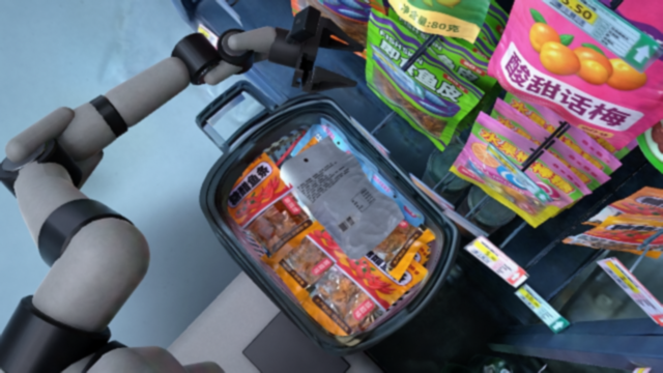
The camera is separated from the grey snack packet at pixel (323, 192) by 47 inches.
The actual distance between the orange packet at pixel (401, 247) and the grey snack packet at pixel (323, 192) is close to 8 inches.
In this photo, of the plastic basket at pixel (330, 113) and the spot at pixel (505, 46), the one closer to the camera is the spot at pixel (505, 46).
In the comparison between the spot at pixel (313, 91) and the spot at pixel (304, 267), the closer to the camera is the spot at pixel (313, 91).
